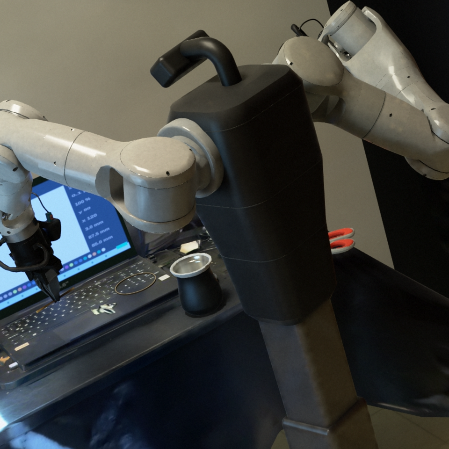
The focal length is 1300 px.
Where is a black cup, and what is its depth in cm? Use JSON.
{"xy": [199, 297], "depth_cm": 245.5}
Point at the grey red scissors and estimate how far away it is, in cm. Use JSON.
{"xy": [349, 242], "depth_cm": 255.3}
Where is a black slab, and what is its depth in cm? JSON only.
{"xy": [2, 377], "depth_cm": 246.6}
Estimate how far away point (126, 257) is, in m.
2.76
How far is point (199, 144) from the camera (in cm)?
202.5
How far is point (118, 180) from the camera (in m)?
2.05
